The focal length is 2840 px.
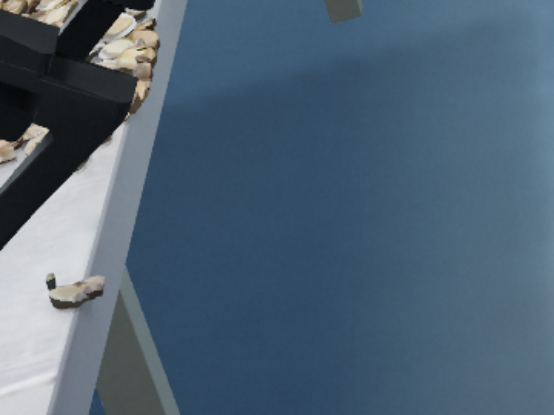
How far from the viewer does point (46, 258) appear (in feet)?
3.348

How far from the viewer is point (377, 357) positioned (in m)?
2.636

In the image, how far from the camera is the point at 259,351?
2729 mm

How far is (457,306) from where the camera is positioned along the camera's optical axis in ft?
8.799

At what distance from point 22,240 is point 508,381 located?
1.502 metres

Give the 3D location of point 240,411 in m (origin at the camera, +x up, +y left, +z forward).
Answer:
(-0.188, 0.033, 2.622)

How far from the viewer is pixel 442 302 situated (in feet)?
8.864

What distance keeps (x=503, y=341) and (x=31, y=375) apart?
1.679 m

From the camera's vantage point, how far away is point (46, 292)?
99.2 cm

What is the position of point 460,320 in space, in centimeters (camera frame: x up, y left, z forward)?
(-10.6, -17.2, 265.3)

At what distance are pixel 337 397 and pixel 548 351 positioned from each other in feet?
0.650

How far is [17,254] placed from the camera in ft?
3.391

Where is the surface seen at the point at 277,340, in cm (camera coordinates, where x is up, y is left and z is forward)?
(-12.8, -0.1, 273.8)

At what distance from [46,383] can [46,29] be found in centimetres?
25.0

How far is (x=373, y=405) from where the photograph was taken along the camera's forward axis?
8.367 ft

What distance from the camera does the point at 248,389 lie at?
104.68 inches
